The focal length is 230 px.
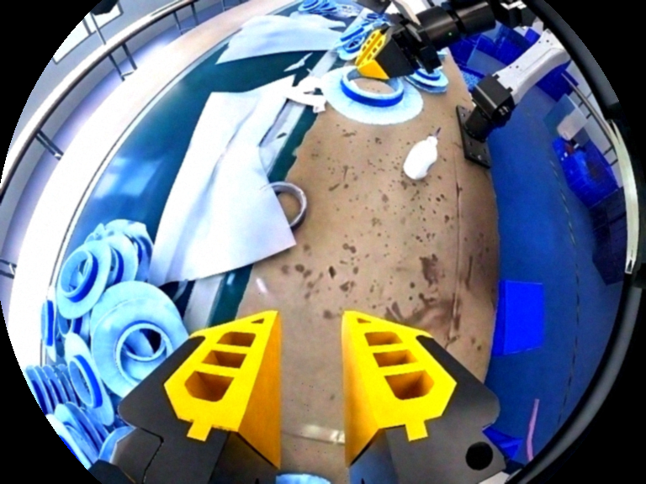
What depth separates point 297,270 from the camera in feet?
0.972

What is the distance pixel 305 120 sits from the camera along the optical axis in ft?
1.294

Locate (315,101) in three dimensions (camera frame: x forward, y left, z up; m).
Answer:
(0.401, 0.016, 0.288)

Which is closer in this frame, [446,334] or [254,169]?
[446,334]

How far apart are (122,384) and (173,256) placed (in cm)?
19.6

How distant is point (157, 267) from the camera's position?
27.2cm

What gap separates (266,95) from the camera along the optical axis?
0.415m

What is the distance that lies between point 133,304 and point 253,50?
29.49 inches

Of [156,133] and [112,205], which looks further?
[156,133]

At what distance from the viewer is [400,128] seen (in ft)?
1.308

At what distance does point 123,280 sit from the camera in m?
0.226

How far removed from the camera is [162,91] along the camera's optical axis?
0.447m

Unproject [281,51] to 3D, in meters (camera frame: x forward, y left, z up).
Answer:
(0.504, 0.126, 0.575)

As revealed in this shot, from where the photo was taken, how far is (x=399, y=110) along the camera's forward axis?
228 mm

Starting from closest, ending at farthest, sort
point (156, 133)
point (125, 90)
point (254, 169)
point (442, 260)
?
point (442, 260), point (254, 169), point (156, 133), point (125, 90)

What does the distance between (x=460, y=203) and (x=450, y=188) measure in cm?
3.3

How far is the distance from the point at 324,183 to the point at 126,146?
1.678ft
